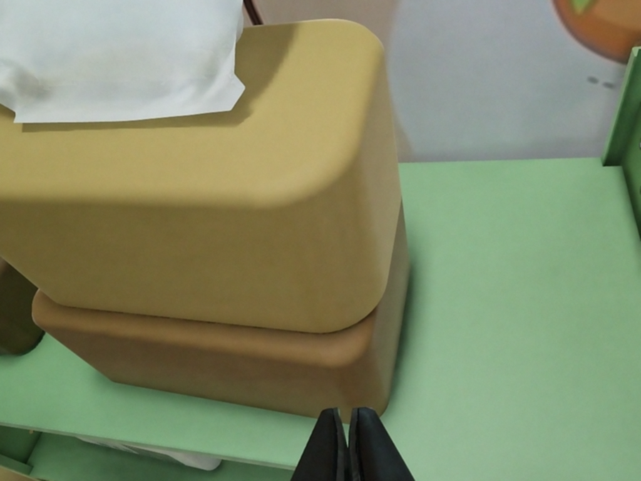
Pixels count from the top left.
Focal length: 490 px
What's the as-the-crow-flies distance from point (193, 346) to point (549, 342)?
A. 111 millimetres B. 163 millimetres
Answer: B
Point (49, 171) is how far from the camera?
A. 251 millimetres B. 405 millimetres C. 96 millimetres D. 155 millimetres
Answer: D
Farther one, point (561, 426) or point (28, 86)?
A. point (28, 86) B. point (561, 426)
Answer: B
